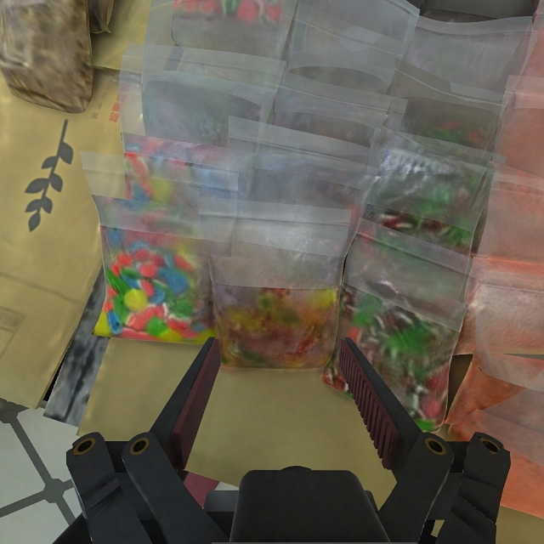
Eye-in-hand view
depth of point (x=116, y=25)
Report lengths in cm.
31.6 centimetres
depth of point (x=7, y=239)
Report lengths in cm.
29.9 centimetres
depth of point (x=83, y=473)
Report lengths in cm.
7.0 centimetres
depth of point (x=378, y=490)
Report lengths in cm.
23.3 centimetres
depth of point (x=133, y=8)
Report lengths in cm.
32.3 centimetres
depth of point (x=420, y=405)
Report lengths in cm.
21.7 centimetres
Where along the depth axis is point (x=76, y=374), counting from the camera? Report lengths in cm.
25.7 centimetres
